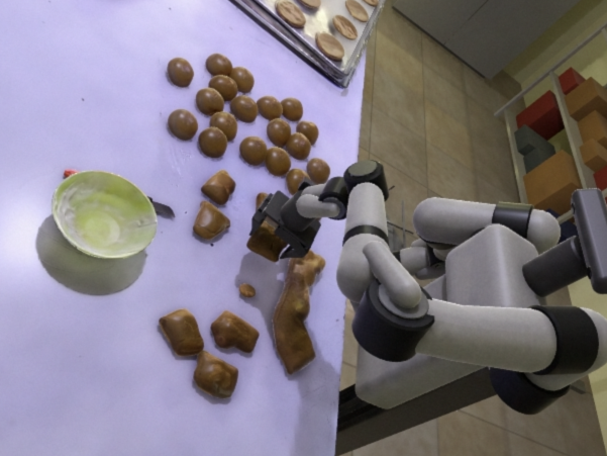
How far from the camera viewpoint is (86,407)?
76.7cm

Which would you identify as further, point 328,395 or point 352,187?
point 328,395

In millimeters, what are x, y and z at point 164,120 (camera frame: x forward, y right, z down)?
(1127, -279, -215)

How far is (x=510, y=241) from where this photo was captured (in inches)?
34.11

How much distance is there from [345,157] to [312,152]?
0.360 feet

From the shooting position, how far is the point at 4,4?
3.458 feet

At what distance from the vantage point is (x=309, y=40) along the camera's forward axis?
5.078 feet

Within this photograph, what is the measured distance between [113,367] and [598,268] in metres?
0.693

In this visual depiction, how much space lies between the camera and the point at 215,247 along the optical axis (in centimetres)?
103.4

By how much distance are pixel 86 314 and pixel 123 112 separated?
1.402 ft

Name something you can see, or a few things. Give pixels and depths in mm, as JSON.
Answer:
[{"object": "light green bowl", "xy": [124, 215], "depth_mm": 942}, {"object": "long brown dough log", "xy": [291, 335], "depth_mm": 984}, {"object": "brown dough portion", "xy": [243, 336], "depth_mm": 938}, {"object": "dough ball", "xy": [276, 132], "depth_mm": 1263}]

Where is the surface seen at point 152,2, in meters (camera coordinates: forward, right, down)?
(1.296, -0.347, -0.517)

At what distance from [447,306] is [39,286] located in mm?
582

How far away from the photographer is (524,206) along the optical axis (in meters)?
0.946

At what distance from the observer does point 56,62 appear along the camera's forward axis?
105.1 cm

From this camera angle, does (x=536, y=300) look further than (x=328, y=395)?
No

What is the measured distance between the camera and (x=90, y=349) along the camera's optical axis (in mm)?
812

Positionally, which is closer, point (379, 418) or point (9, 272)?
point (9, 272)
